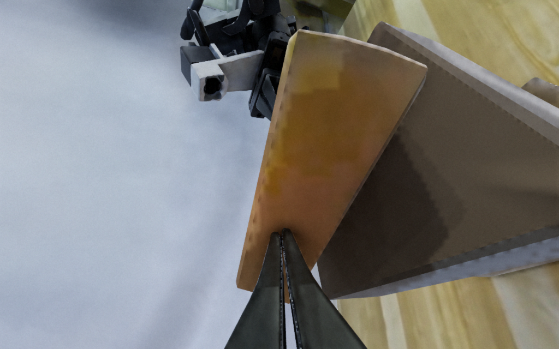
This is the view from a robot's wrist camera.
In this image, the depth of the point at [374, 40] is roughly 5.3 in.
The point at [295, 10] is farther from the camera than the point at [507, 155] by 34.8 in.
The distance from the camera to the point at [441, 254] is 3.1 in.
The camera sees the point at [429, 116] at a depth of 3.6 in.
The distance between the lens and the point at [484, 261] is 2.9 in.
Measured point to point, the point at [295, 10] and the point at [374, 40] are 43.1 in apart.
